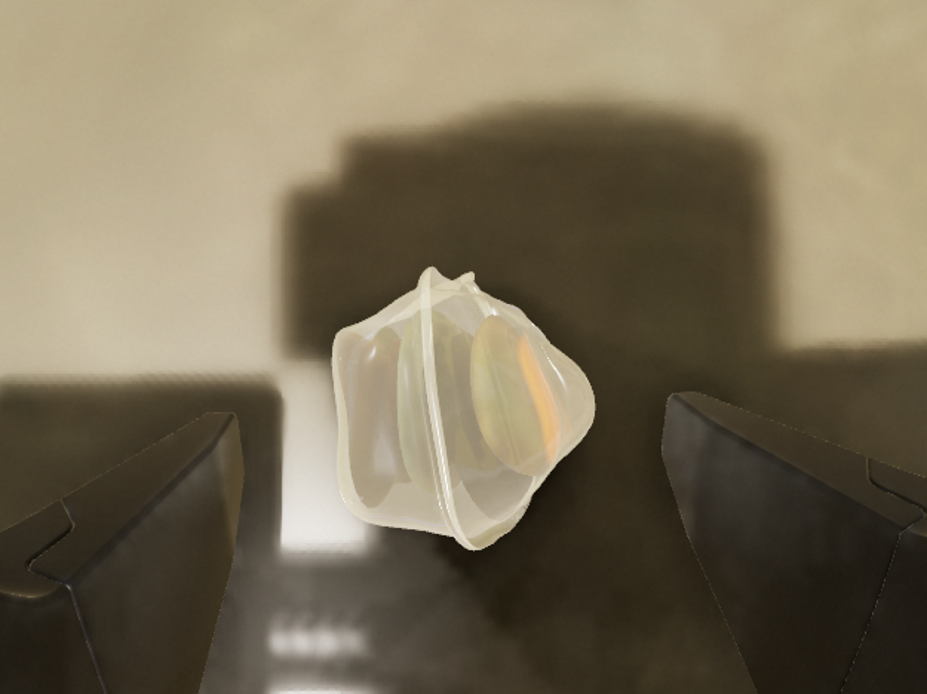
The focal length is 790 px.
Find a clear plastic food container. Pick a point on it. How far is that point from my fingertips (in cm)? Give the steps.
Where the fingertips would meet: pixel (456, 441), depth ≈ 10.9 cm
Clear plastic food container: pixel (502, 411), depth ≈ 10.2 cm
Forward = object depth − fingertip depth = 10.2 − 10.9 = -0.7 cm
Right of the fingertips ≈ 0.5 cm
Down from the fingertips ≈ -0.6 cm
Distance = √(forward² + right² + down²) = √((-0.7)² + 0.5² + (-0.6)²) = 1.0 cm
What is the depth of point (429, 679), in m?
0.120
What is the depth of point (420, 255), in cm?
13.7
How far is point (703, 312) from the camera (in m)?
0.134
